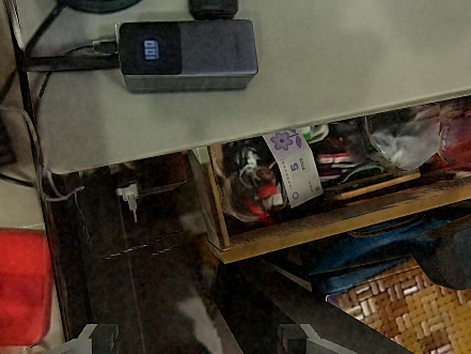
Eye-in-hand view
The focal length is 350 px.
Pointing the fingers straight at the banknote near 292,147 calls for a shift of 148 mm right and 111 mm up.
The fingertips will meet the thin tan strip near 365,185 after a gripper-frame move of 244 mm right, 55 mm up and 332 mm forward.
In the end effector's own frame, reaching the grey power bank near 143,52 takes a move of 47 mm left, 187 mm up and 175 mm forward.
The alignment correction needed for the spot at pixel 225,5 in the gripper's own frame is 34 mm right and 250 mm up.
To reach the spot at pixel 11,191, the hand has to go left.
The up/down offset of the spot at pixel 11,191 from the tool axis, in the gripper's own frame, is 54 mm up.
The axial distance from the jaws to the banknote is 365 mm.
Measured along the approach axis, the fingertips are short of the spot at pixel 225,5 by 228 mm.
